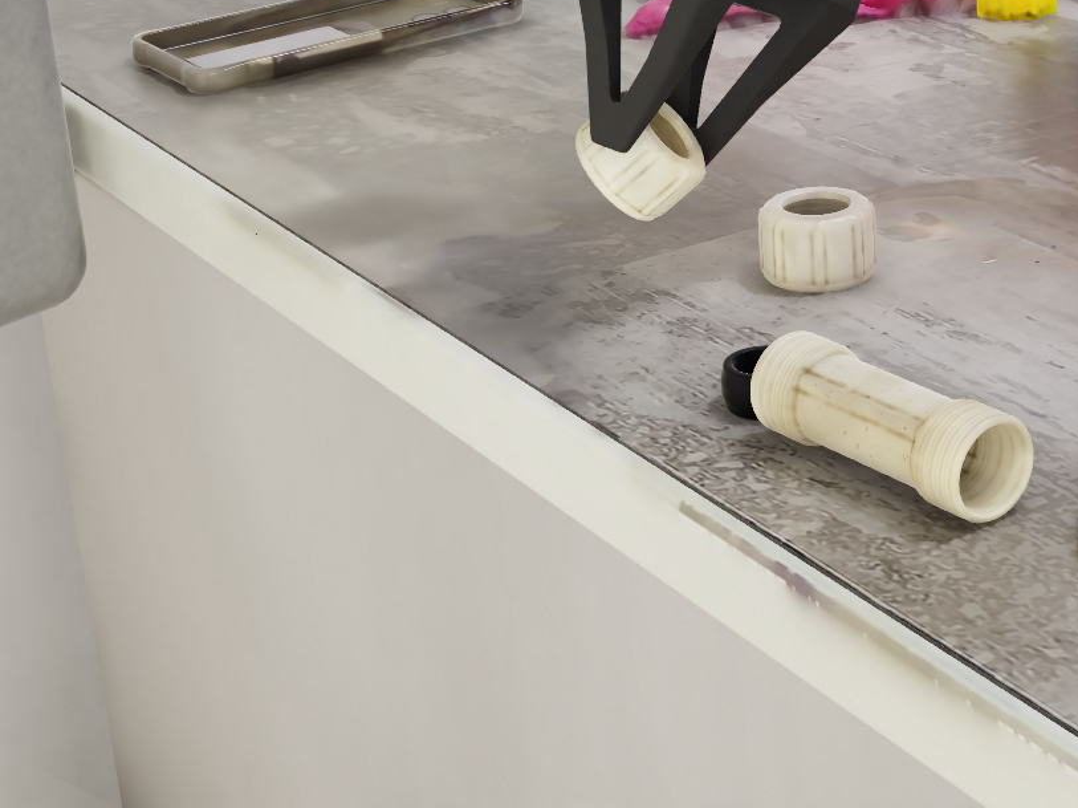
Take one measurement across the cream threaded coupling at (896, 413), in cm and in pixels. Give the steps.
Real size ≈ 2.6 cm
Opposite edges: (873, 468), (910, 382)
Size in pixels = √((910 − 873)² + (468 − 382)²) = 94 px
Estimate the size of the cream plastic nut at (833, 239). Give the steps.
Real size ≈ 4.0 cm
Opposite edges: (758, 239), (876, 239)
Size in pixels = 876 − 758 = 118 px
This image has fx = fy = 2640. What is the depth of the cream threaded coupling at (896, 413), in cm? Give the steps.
Depth = focal length × real size ÷ size in pixels = 2640 × 2.6 ÷ 94 = 73.0 cm
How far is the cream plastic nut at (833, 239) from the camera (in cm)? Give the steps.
Depth = focal length × real size ÷ size in pixels = 2640 × 4.0 ÷ 118 = 89.5 cm
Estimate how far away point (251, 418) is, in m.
1.86
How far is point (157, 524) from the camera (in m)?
2.12
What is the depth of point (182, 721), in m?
2.20
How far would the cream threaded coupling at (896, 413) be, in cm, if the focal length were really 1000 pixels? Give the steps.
Depth = focal length × real size ÷ size in pixels = 1000 × 2.6 ÷ 94 = 27.7 cm
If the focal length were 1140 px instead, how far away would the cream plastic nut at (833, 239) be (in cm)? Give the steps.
Depth = focal length × real size ÷ size in pixels = 1140 × 4.0 ÷ 118 = 38.6 cm
